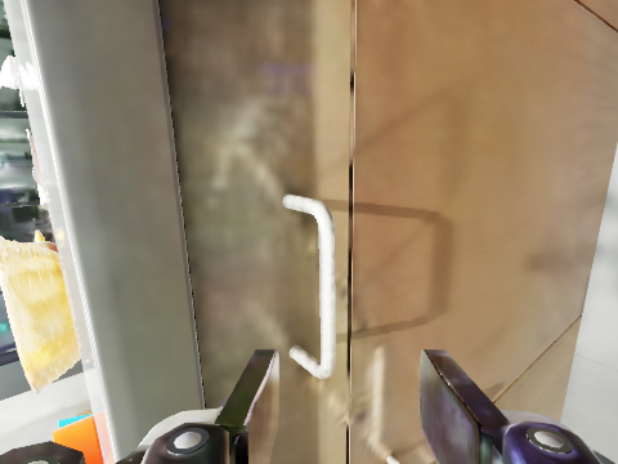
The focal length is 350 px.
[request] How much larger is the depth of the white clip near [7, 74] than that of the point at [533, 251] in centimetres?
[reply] 12.0 centimeters
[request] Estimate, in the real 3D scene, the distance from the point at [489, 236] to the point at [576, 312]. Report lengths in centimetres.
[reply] 47.6 centimeters
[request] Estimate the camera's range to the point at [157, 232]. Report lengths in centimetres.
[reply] 14.0 centimeters
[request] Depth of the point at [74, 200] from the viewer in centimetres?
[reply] 12.2 centimeters
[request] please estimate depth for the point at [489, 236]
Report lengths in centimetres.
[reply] 36.4 centimeters
